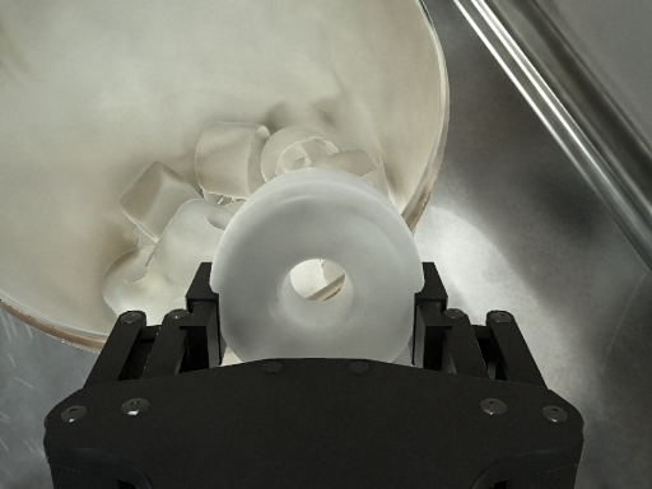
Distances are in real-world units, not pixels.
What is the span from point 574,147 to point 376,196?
1.445 ft

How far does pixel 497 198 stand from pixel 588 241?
7.6cm

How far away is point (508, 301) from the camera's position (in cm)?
53.2

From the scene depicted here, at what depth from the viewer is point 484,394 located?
123mm

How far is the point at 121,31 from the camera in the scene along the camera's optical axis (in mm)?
399

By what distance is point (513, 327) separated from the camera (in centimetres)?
15.4

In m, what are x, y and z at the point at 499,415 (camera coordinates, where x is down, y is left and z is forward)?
(0.028, -0.029, 0.117)

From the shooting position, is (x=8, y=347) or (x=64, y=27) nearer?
(x=64, y=27)

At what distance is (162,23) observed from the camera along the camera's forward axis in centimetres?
40.8

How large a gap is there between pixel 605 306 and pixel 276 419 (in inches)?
18.25

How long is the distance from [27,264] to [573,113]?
1.403ft

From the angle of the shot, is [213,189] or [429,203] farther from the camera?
[429,203]

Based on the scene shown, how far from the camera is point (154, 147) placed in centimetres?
49.6

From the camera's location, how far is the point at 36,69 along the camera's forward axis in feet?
1.21

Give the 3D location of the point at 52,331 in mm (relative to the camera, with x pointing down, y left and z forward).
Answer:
(33, 102, 267)

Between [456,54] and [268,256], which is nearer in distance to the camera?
[268,256]

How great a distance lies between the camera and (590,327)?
52.1 cm
